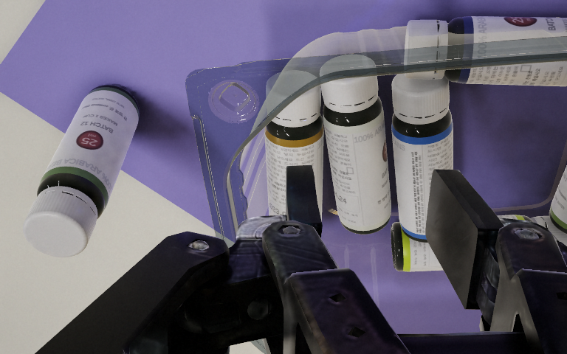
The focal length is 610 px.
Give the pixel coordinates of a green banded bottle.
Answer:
(101, 125)

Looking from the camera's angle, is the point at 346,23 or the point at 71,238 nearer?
the point at 71,238

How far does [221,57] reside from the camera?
24.5 cm

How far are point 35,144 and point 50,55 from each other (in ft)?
0.16

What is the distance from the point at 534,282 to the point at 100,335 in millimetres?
71

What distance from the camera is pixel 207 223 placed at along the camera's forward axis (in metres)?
0.30

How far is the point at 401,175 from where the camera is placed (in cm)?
25.4

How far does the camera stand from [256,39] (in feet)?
0.79

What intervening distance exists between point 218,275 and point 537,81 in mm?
150

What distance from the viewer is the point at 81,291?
1.127 feet

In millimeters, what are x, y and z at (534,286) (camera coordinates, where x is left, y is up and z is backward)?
(-41, -18, -101)

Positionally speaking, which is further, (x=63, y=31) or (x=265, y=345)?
(x=63, y=31)

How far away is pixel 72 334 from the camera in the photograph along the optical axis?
9.3cm

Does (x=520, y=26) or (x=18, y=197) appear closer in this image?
(x=520, y=26)

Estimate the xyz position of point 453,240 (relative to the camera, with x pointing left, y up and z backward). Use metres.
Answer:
(-0.042, -0.016, -0.151)

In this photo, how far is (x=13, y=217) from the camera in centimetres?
30.8

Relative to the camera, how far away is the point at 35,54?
0.25m

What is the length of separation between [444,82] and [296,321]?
152mm
